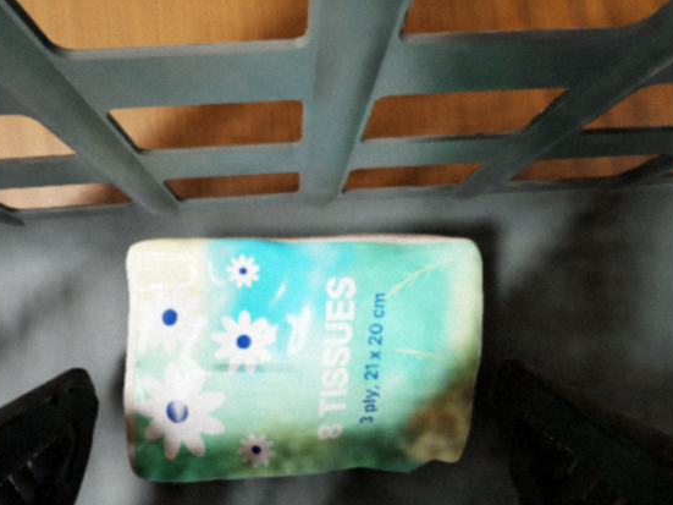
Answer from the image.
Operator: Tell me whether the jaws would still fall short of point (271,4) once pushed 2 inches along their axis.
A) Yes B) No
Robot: A) Yes
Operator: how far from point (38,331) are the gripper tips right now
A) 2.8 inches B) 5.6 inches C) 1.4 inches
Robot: A) 2.8 inches
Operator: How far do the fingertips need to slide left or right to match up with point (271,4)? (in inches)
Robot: left: 0.2 inches
